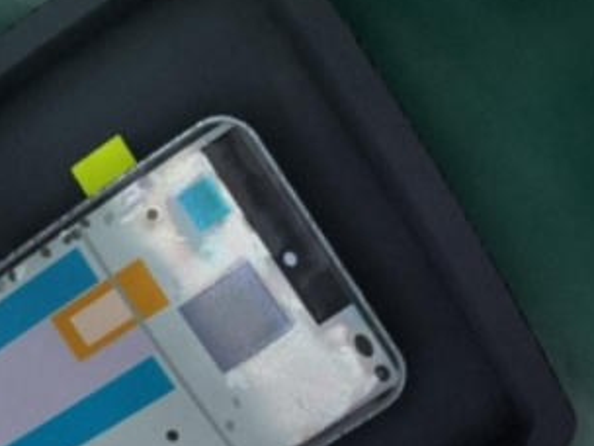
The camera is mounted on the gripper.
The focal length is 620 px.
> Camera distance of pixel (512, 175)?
Approximately 5.8 in
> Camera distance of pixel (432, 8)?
Approximately 5.7 in
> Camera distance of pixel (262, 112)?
Approximately 5.5 in
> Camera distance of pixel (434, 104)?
Approximately 5.7 in
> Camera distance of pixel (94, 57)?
Approximately 5.4 in
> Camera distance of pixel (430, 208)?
Approximately 5.2 in
